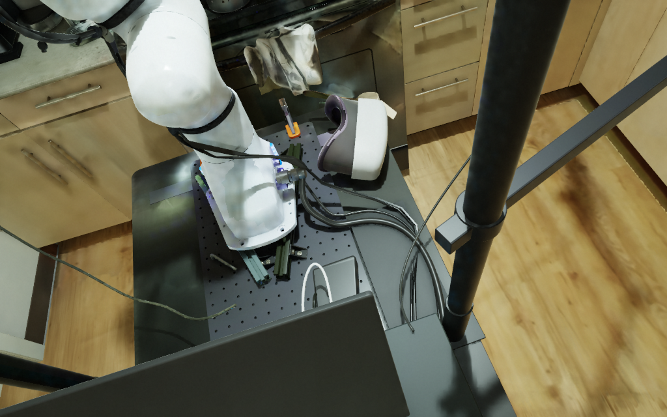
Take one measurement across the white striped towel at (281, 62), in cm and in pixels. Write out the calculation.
Actual size ≈ 17.9 cm
Edge pixels: (250, 69), (318, 54)
Apparent size = √((318 − 250)² + (69 − 54)²) = 70 px
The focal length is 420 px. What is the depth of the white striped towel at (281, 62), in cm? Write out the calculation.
Depth = focal length × actual size / apparent size = 420 × 17.9 / 70 = 107.4 cm
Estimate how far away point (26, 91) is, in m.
1.20
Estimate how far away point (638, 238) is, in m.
1.49
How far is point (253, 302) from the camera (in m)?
0.77
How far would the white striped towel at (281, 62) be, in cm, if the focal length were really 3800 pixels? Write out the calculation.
Depth = focal length × actual size / apparent size = 3800 × 17.9 / 70 = 971.7 cm
